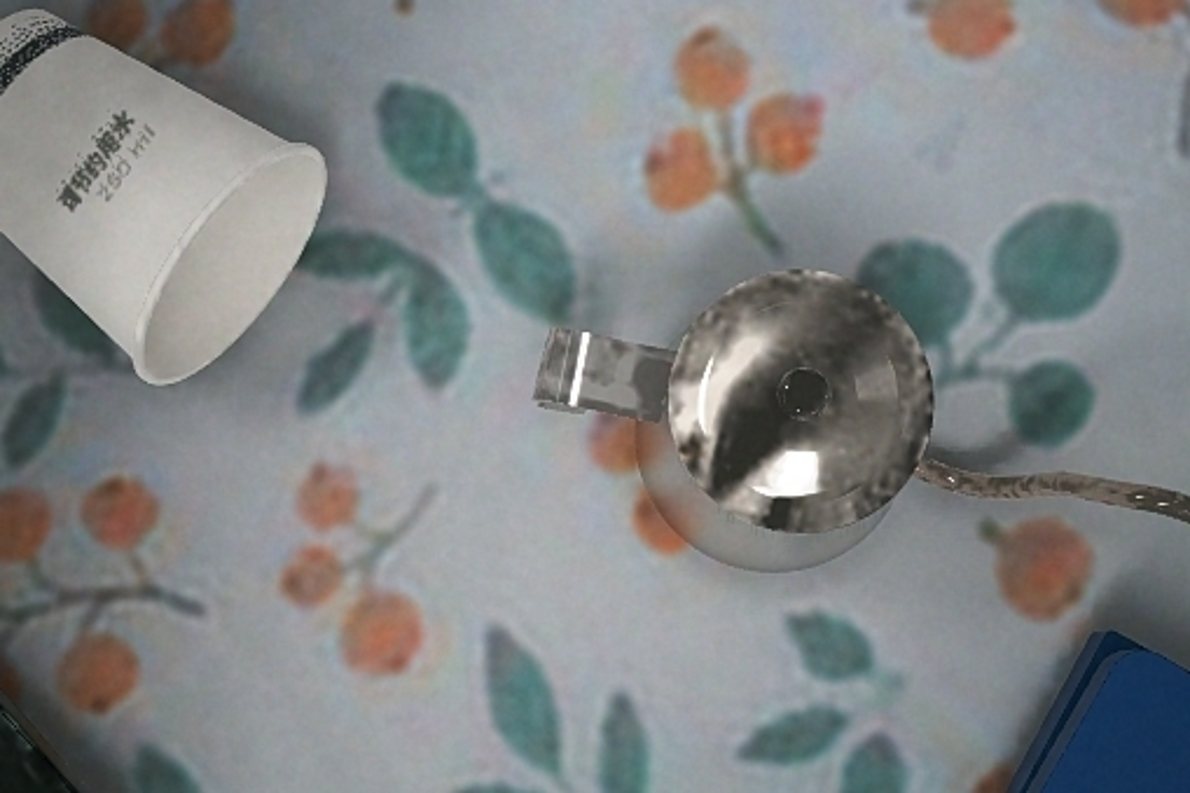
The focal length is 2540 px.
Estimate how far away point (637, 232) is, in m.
0.703
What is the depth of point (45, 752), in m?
0.659
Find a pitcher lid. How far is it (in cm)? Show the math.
Pixel: (800, 373)
Edge pixels: (706, 306), (895, 495)
Size in the image = √((895 − 706)² + (495 − 306)²) = 267 px
Real size ≈ 6.5 cm
Depth = focal length × real size ÷ size in the image = 2540 × 6.5 ÷ 267 = 61.8 cm
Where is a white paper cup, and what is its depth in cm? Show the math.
Pixel: (90, 197)
Edge pixels: (32, 264), (200, 96)
Size in the image = √((200 − 32)² + (264 − 96)²) = 238 px
Real size ≈ 6.2 cm
Depth = focal length × real size ÷ size in the image = 2540 × 6.2 ÷ 238 = 66.2 cm
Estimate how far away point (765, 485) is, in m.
0.617
